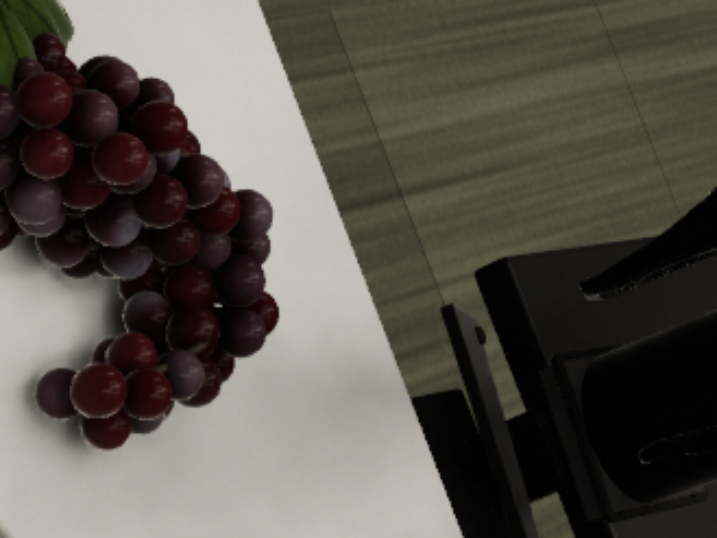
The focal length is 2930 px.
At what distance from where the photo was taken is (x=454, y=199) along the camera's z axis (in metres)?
2.82

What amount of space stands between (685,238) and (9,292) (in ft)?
0.85

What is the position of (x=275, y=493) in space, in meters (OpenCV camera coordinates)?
(-0.034, 0.093, 1.213)

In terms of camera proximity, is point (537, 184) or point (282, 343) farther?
point (537, 184)

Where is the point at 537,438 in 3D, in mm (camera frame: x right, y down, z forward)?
(85, 81, 1406)

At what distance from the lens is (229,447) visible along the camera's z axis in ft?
3.94

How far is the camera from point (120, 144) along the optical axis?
42.56 inches

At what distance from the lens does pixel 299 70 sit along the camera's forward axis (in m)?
2.69

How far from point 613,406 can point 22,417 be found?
0.31m

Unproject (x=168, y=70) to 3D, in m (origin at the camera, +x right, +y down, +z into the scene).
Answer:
(-0.081, -0.085, 1.254)

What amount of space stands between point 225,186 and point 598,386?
24.9 cm

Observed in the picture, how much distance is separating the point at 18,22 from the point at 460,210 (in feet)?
5.68

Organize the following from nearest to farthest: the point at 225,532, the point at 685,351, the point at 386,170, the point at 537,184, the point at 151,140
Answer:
the point at 151,140 → the point at 225,532 → the point at 685,351 → the point at 386,170 → the point at 537,184

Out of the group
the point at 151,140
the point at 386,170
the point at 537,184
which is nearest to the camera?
the point at 151,140

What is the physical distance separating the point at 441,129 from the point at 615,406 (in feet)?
5.07

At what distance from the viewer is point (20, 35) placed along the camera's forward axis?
3.601 ft

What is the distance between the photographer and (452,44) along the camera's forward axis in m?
2.91

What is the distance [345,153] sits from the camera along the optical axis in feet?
8.85

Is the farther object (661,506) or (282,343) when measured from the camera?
(661,506)

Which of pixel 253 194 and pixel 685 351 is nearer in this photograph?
pixel 253 194

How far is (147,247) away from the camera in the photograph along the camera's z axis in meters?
1.14

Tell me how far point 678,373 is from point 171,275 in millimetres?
254

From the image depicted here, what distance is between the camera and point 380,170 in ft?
8.96
